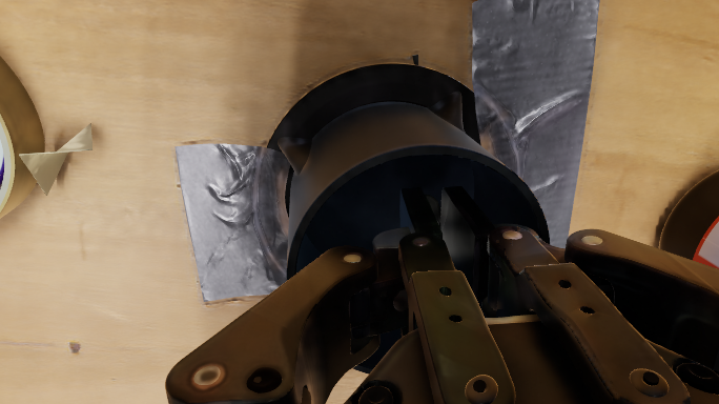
What's the hand-relative offset to the tape roll? Answer: 14.0 centimeters left; 2.8 centimeters up; 1.7 centimeters forward
